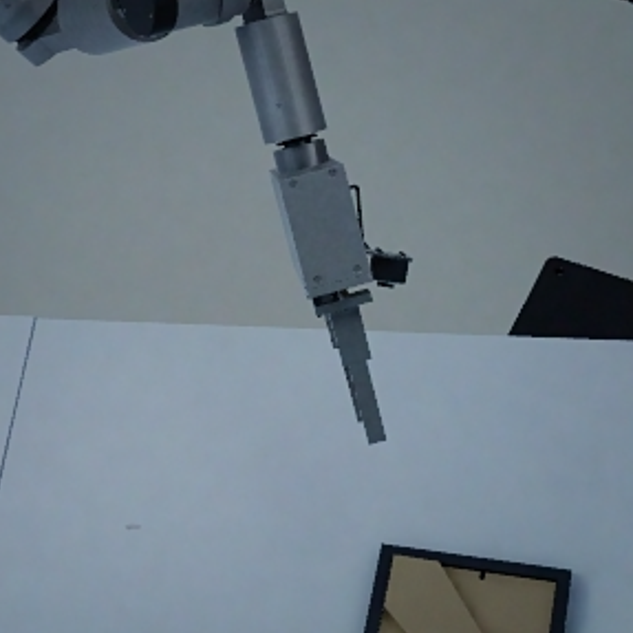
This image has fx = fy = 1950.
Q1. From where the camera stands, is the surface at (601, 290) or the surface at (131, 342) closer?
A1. the surface at (131, 342)

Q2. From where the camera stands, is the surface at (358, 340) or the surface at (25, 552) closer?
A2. the surface at (358, 340)

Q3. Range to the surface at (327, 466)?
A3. 1.59 metres

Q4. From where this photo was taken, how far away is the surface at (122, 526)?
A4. 1.57 metres

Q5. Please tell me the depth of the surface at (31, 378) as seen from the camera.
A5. 1.66 metres

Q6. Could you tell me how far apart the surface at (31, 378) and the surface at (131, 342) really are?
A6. 0.09 metres

